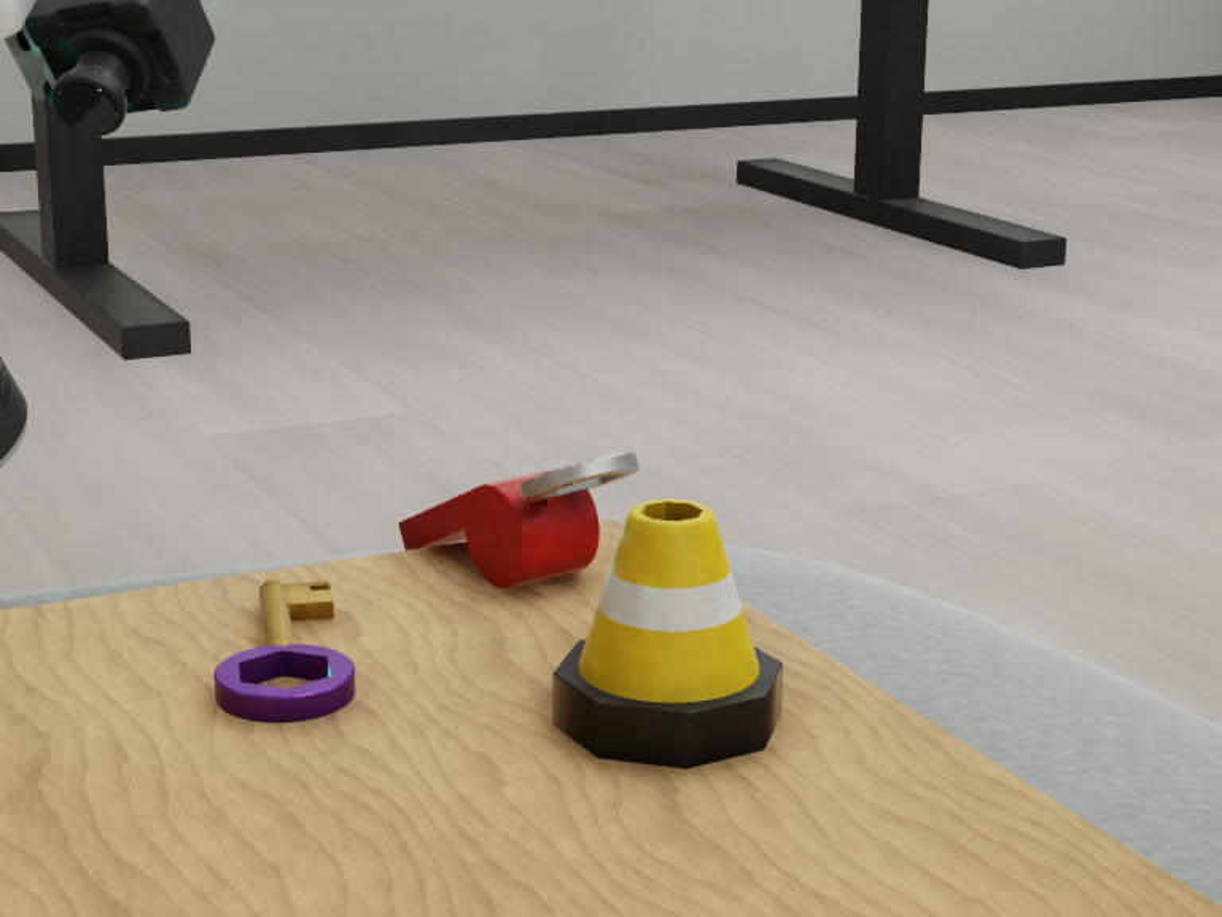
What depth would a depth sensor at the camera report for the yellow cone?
I'd say 31 cm.
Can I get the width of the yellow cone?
Approximately 3 cm.
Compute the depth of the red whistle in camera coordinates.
38 cm, roughly.
